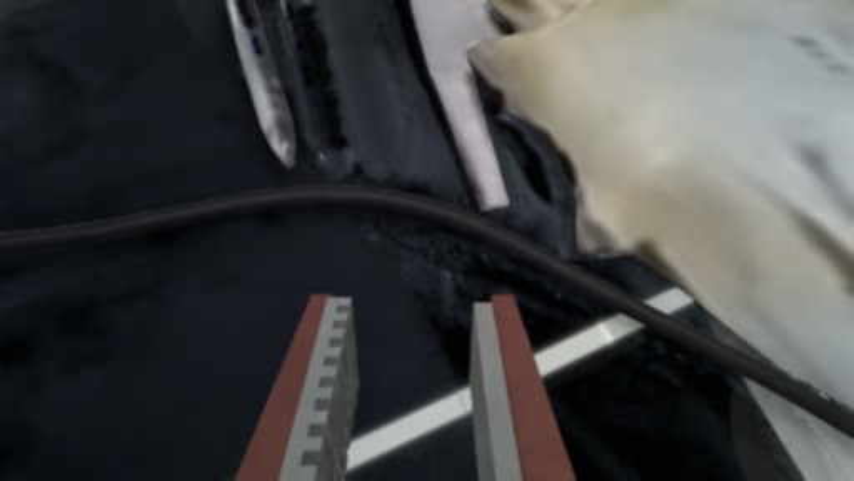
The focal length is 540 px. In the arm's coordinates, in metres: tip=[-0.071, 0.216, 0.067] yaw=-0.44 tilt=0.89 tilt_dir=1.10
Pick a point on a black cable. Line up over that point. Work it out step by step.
Black cable: pixel (207, 209)
Where the gripper would land: (410, 380)
Offset right in the picture ≈ -0.062 m
Offset up in the picture ≈ 0.049 m
Picture right, in the arm's axes = (cos(yaw), sin(yaw)) = (cos(-0.44), sin(-0.44)) = (0.905, -0.426)
Picture up, in the arm's axes = (-sin(yaw), cos(yaw)) = (0.426, 0.905)
Move = offset right × picture right + offset up × picture up = -0.062 × (0.905, -0.426) + 0.049 × (0.426, 0.905) = (-0.035, 0.071) m
New position = tip + move = (-0.071, 0.216) + (-0.035, 0.071) = (-0.106, 0.287) m
Length of the move = √((-0.035)² + 0.071²) = 0.079 m
Lined up before moving (within 0.02 m)? 0.079 ≥ 0.02, so no
